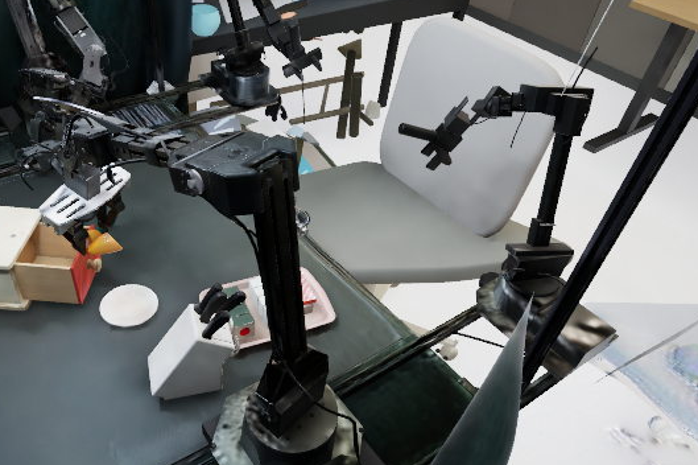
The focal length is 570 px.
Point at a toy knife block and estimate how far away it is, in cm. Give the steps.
Position in the image: (180, 357)
Endpoints: (159, 342), (221, 375)
Size in the image = √((221 − 159)² + (375 − 342)²) = 70 px
Actual size ≈ 11.1 cm
Distance from the camera = focal length × actual size ÷ size in the image = 570 × 11.1 ÷ 70 = 90.4 cm
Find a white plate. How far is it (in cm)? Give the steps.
Position in the image: (128, 303)
Endpoints: (100, 305), (158, 305)
Size in the image = 158 − 100 = 58 px
Actual size ≈ 10.0 cm
Distance from the camera = focal length × actual size ÷ size in the image = 570 × 10.0 ÷ 58 = 98.3 cm
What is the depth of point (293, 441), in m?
0.722
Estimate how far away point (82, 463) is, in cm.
80.7
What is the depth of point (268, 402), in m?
0.673
